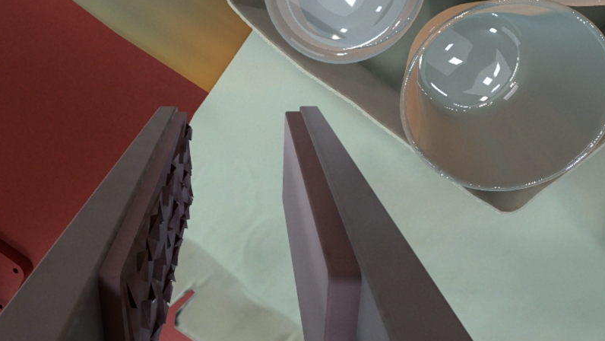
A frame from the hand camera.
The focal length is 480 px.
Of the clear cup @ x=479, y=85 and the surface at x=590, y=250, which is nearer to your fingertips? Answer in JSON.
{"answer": "clear cup @ x=479, y=85"}
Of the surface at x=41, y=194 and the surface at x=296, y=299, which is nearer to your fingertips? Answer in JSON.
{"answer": "surface at x=296, y=299"}
